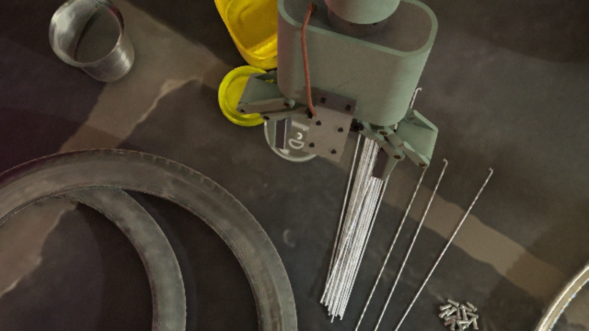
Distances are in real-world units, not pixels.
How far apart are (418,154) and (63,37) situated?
51.6cm

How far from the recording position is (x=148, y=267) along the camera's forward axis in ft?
2.940

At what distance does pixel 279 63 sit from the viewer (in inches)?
20.98

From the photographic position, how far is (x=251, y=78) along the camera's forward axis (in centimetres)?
61.1

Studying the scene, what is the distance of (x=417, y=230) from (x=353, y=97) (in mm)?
433

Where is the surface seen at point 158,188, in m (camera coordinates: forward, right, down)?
(0.884, -0.154, 0.027)

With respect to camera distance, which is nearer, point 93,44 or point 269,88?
point 269,88

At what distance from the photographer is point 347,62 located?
19.43 inches

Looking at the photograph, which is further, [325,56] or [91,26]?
[91,26]

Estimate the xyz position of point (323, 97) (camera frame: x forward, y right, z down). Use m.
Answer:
(0.534, 0.020, -0.047)

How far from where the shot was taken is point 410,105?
3.156ft

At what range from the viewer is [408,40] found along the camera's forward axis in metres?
0.475

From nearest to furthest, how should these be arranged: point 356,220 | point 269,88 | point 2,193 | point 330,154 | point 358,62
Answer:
1. point 358,62
2. point 330,154
3. point 269,88
4. point 2,193
5. point 356,220

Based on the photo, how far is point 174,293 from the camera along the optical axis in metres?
0.887

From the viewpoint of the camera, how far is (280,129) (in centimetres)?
62.4

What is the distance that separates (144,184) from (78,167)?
0.075 m

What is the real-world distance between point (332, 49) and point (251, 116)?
48.6 cm
